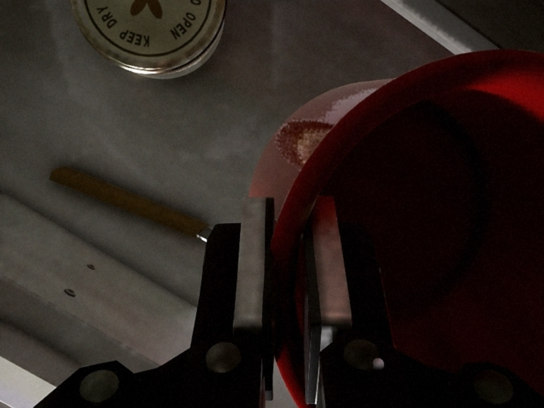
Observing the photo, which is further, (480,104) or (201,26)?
(201,26)

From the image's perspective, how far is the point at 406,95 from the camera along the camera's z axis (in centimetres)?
11.6

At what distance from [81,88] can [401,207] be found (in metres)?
0.25

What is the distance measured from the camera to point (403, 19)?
0.39 metres

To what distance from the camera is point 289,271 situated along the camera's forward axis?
0.12 meters

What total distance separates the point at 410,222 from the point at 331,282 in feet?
0.32

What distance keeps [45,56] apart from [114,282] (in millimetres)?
141

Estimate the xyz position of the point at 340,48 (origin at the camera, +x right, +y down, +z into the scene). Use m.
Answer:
(0.042, -0.096, 0.391)

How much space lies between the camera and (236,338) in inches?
3.89

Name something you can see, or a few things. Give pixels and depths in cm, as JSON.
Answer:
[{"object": "brown utensil", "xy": [198, 231], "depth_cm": 38.6}]

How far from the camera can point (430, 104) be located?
0.19 metres

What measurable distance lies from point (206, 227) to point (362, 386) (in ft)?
1.01

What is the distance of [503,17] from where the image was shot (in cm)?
21.3

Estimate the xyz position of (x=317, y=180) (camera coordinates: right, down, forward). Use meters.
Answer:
(0.008, -0.004, 0.116)

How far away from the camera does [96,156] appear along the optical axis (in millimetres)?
387

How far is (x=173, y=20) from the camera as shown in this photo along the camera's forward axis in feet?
0.96

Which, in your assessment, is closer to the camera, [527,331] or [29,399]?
[527,331]

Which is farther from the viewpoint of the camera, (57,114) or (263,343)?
(57,114)
